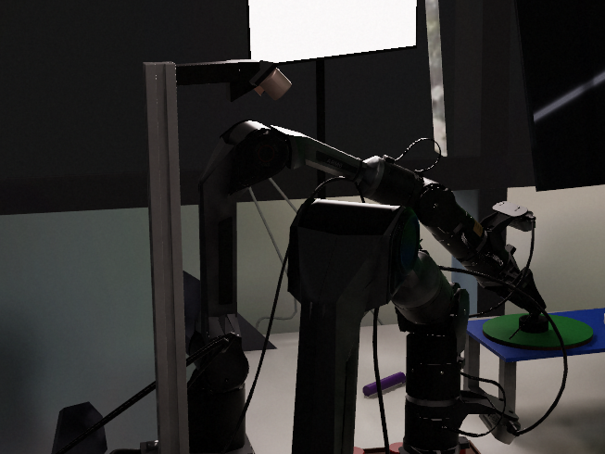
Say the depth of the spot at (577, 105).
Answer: 2.11 m
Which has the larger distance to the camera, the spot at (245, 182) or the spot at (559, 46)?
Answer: The spot at (559, 46)
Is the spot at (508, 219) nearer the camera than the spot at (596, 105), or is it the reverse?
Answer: The spot at (508, 219)
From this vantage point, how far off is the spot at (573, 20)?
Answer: 2.11 m
